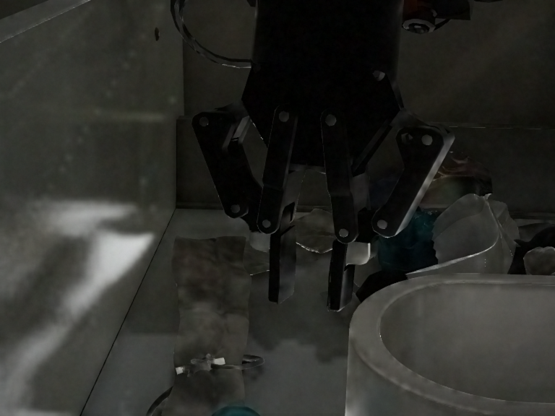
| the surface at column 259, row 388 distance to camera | 0.435 metres |
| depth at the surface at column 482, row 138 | 0.664 metres |
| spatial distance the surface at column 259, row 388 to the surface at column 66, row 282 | 0.117 metres |
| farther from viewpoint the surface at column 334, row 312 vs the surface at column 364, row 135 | the surface at column 334, row 312 |
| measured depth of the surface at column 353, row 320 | 0.358 metres |
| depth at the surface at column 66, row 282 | 0.381 metres |
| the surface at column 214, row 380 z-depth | 0.418 metres |
